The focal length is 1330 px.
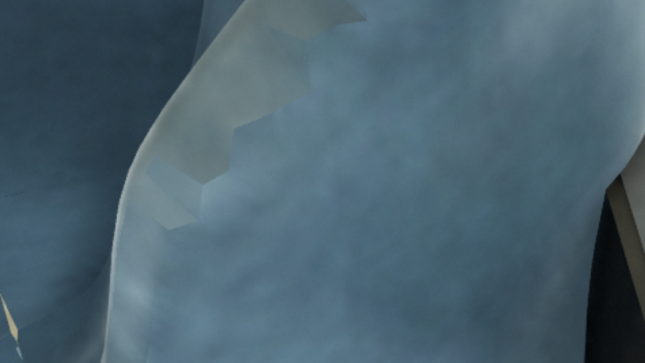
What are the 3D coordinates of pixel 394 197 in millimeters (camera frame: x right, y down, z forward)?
(5, 1, 95)

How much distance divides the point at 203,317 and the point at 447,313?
2.1 centimetres

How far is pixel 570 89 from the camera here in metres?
0.103

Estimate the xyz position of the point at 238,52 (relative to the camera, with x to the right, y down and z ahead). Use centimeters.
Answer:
(-0.6, -0.8, 8.7)

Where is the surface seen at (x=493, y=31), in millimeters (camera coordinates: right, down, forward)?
(11, -10, 89)

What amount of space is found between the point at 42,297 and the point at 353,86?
0.088 meters

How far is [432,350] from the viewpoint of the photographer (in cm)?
10.6

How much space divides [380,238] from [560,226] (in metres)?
0.019

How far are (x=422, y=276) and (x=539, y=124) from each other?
1.4 cm

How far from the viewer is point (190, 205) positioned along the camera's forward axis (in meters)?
0.089

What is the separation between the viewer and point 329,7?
0.274 ft

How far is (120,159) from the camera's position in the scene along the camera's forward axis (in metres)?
0.148

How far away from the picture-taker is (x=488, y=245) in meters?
0.103

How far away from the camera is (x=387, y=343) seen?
104 millimetres

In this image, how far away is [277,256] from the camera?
0.093 m

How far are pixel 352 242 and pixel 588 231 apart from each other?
0.087ft

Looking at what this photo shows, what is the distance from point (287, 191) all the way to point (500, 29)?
18 millimetres

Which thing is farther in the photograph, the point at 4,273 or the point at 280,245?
the point at 4,273

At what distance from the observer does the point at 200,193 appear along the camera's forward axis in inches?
3.49
